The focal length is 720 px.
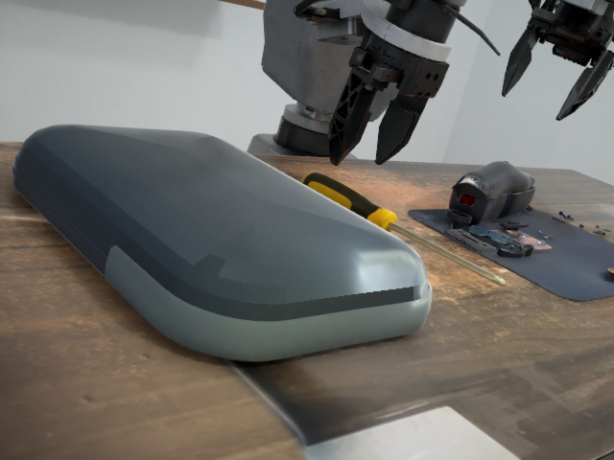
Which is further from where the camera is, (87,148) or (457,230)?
(457,230)

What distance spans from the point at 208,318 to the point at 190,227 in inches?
2.23

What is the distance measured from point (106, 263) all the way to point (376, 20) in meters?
0.281

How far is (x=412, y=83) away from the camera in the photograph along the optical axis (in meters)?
0.525

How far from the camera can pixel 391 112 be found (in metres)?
0.594

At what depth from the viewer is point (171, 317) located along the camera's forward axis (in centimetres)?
33.2

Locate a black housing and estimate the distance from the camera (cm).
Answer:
(475, 213), 64.0 cm

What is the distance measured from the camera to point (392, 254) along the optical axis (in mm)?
402

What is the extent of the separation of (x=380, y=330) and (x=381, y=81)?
21.6 cm

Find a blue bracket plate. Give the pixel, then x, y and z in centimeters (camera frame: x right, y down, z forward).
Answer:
(499,239), at (16.6, 0.8, 62.1)

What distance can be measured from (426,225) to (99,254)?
1.098 feet

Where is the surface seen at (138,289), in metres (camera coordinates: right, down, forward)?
(-0.082, 0.029, 0.349)

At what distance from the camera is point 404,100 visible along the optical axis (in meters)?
0.592

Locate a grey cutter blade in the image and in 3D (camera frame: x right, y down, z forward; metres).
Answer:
[472, 240], at (0.141, 0.009, 0.615)

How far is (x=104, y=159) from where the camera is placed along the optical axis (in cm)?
43.2

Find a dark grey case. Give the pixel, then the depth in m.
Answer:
[205, 279], 0.330 m

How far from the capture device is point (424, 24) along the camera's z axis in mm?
515

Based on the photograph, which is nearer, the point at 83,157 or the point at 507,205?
the point at 83,157

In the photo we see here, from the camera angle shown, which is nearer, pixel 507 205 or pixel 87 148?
pixel 87 148

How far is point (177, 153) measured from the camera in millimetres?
469

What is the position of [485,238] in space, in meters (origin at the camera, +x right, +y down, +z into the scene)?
(0.158, 0.007, 0.639)
